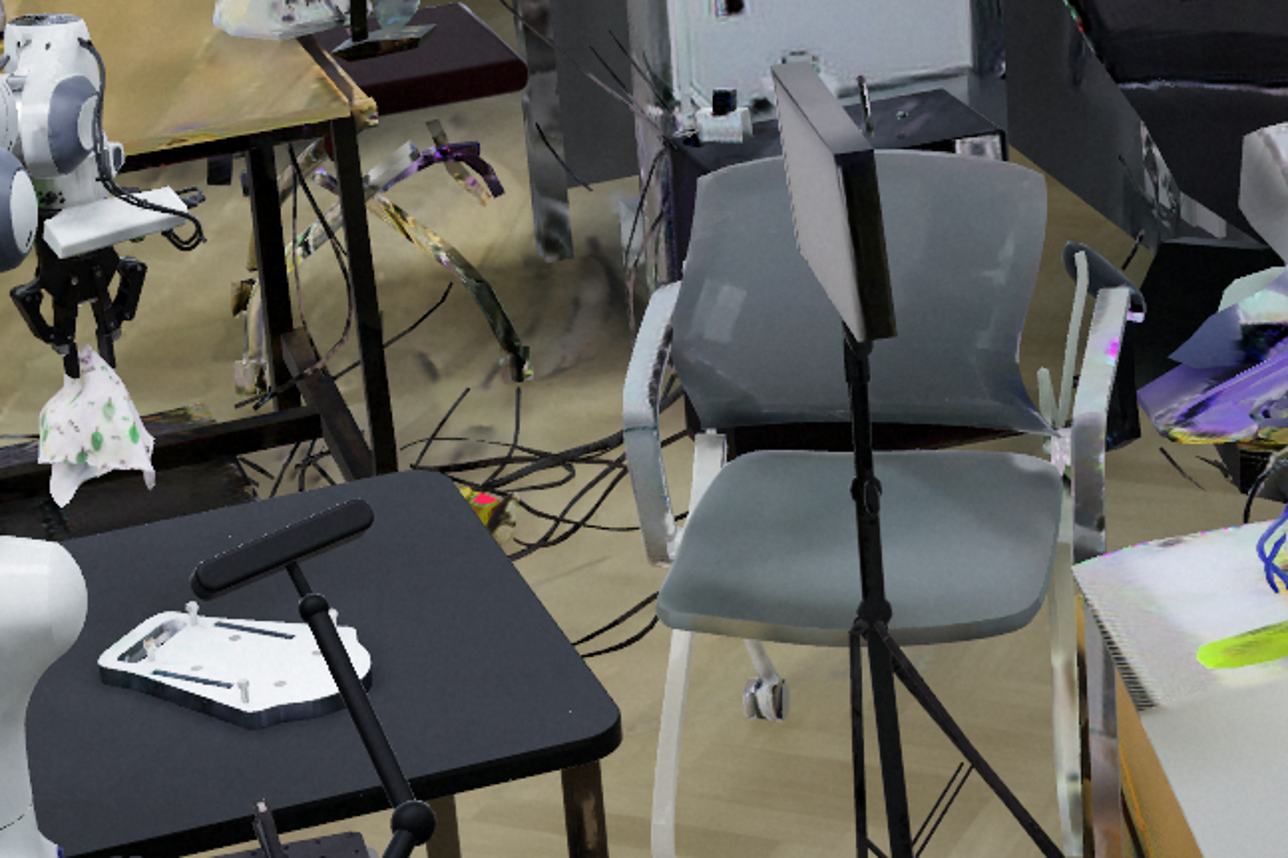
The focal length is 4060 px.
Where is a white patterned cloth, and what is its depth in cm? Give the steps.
Location: (76, 434)
Opposite edges: (39, 432), (137, 413)
Size in the image = sqrt((137 - 39)^2 + (432 - 413)^2) = 100 px
Physical size: about 9.9 cm
Depth = focal length * physical size / size in the image = 4060 * 9.9 / 100 = 401.9 cm
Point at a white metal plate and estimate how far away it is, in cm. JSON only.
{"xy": [275, 677], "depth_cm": 400.5}
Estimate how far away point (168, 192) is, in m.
3.82
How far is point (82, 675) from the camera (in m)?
4.09
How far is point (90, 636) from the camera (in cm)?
417.1
